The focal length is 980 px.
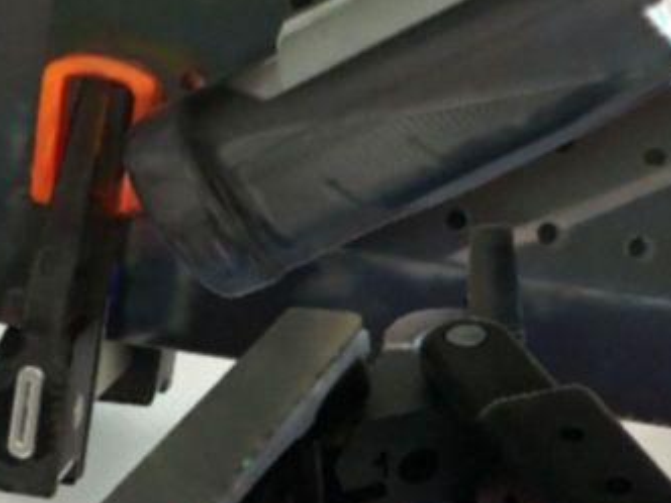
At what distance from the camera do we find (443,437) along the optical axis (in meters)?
0.120

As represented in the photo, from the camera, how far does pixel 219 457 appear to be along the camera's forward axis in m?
0.097

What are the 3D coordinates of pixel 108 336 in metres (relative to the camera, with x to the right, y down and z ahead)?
(-0.062, 0.023, 0.284)

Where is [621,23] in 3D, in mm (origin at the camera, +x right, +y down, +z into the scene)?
(61, -49, 203)

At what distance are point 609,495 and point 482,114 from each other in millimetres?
137

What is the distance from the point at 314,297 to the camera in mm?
280

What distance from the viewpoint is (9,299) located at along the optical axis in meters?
0.284

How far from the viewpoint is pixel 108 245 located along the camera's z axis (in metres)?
0.259

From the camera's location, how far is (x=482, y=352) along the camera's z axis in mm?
119

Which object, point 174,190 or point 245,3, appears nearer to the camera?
point 174,190

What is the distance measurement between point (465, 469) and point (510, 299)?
26mm

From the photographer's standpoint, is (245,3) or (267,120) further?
(245,3)

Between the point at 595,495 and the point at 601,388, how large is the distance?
0.661 feet

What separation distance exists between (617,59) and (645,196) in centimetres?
6.5

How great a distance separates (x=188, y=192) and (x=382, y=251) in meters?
0.066

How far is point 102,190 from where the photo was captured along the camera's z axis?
0.256 metres

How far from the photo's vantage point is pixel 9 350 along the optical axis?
239 millimetres

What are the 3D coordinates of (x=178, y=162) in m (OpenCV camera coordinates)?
(-0.033, -0.019, 0.217)

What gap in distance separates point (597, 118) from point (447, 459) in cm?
11.9

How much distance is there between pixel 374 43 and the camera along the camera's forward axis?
21.2 cm
